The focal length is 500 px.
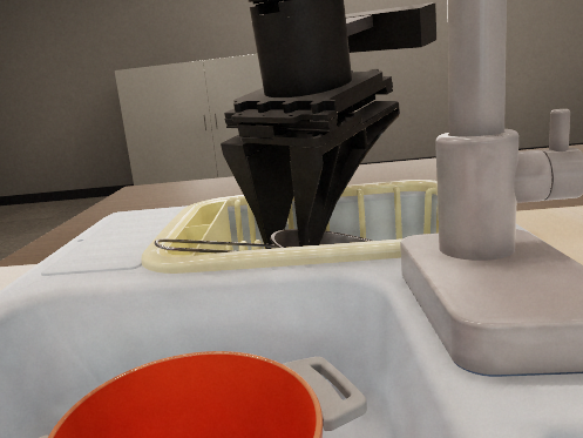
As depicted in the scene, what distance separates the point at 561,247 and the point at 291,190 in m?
0.289

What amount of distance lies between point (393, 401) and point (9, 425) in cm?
16.7

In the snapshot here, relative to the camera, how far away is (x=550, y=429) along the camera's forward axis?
125mm

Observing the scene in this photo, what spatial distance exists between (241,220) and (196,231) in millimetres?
64

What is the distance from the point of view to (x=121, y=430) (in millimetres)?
188

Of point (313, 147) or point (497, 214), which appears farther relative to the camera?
point (313, 147)

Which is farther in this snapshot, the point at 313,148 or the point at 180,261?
the point at 313,148

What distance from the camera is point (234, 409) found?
0.664ft

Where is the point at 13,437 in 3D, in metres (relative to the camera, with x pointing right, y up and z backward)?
(-0.124, -0.098, -0.217)

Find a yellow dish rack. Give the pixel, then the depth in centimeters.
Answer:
(194, 227), 31.4 centimeters

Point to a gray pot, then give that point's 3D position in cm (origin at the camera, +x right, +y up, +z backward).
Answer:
[289,237], at (-0.2, -1.2, -33.5)

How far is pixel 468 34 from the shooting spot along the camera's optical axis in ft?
0.564

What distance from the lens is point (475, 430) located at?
0.124m

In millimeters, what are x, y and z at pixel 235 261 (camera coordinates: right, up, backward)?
(-28, -20, -242)

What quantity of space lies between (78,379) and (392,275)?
0.164 metres

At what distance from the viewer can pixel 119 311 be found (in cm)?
24.2

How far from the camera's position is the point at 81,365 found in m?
0.248

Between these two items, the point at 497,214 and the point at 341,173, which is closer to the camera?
the point at 497,214

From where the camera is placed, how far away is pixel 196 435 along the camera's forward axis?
205 mm
